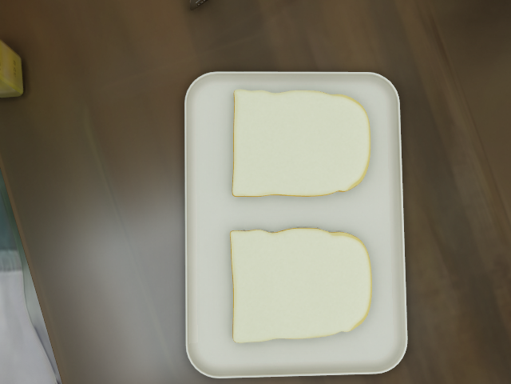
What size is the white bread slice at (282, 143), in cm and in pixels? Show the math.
Real span ~ 14.0 cm
Edges: (233, 142), (370, 145)
Span in the image = sqrt((370 - 233)**2 + (145 - 142)**2) = 137 px
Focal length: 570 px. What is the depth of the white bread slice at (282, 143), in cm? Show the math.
Distance from the camera = focal length * real span / span in the image = 570 * 14.0 / 137 = 58.2 cm
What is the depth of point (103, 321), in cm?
56.6
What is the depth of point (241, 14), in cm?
59.7
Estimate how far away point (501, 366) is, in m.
0.586
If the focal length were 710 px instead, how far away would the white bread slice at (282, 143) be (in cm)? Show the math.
Distance from the camera = focal length * real span / span in the image = 710 * 14.0 / 137 = 72.6 cm
